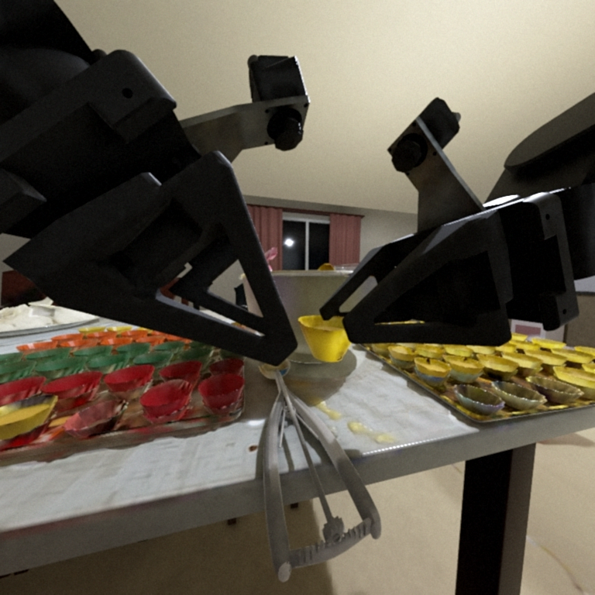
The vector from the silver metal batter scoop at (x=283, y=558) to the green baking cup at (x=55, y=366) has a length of 35 centimeters.
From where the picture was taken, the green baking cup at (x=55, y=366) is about 24 centimeters away.
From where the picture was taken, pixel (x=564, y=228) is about 8 centimeters away.
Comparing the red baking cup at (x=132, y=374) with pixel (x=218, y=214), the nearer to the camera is pixel (x=218, y=214).
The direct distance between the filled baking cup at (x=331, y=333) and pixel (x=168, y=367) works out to 23 centimeters.
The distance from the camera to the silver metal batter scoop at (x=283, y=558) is 8 centimeters.
